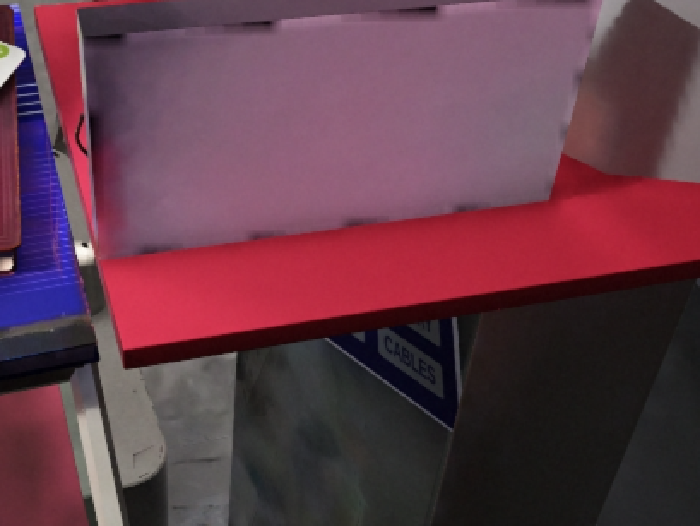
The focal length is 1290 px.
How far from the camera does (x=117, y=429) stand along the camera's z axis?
164.9cm

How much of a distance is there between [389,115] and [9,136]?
8.59 inches

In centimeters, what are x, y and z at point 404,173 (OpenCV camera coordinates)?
(3.1, -5.1, 73.9)

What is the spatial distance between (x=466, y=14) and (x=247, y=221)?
6.81 inches

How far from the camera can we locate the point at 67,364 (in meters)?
0.68

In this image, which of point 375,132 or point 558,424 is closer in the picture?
point 375,132

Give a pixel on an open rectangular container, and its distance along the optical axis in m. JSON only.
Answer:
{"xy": [331, 83], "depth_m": 0.674}

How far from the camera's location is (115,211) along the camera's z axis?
70.1cm

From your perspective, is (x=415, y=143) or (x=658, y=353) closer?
(x=415, y=143)

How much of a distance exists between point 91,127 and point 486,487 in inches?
22.34

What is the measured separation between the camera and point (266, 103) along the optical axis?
67.2cm

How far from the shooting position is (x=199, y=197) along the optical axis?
2.328 feet

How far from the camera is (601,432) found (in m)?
1.02

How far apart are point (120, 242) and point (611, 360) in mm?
404

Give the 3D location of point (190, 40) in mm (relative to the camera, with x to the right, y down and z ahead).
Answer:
(-78, -108, 629)

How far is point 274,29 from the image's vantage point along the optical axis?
63.8 centimetres

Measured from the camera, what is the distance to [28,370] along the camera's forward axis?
26.48 inches
